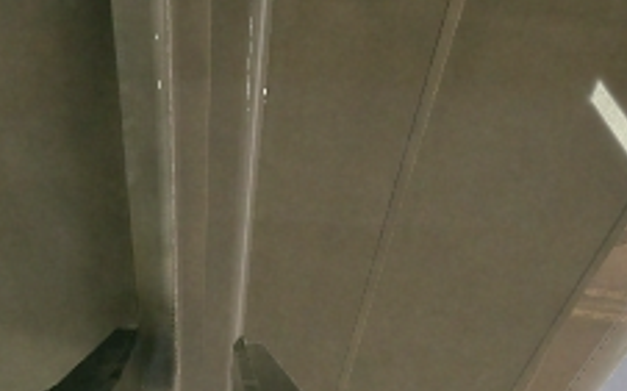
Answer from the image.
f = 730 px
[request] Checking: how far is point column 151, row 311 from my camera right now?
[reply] 0.132 m.
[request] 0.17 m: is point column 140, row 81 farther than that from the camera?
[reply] Nope.
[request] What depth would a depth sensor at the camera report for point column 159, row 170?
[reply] 0.109 m.
